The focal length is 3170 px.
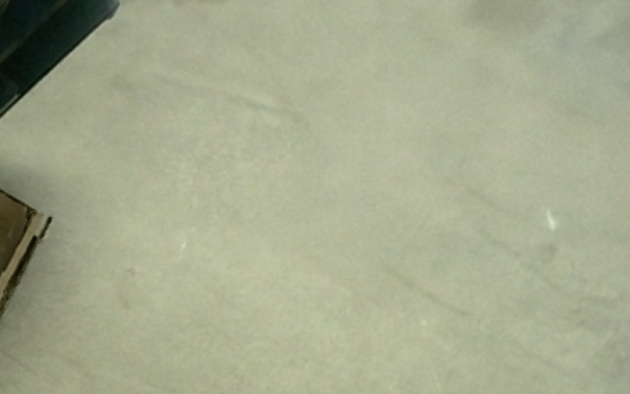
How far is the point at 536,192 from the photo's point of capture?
123.3 centimetres

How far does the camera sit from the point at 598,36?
124.9 cm

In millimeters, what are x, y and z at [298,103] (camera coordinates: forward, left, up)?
(1227, 6, 36)

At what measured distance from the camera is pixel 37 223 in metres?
1.150

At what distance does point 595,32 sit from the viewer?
4.097 feet

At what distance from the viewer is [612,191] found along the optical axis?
1.237 m

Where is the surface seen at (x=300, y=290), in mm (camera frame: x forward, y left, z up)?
(1213, 5, -36)

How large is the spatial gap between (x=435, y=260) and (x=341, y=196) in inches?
1.73

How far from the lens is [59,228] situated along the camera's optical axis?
120.6cm

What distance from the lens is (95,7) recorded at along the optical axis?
1.047 meters

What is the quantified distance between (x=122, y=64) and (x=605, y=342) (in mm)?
215

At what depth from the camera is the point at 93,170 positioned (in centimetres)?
121.1

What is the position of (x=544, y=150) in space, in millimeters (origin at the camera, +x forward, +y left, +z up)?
(1237, -90, 18)

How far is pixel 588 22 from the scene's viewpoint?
124.9 cm
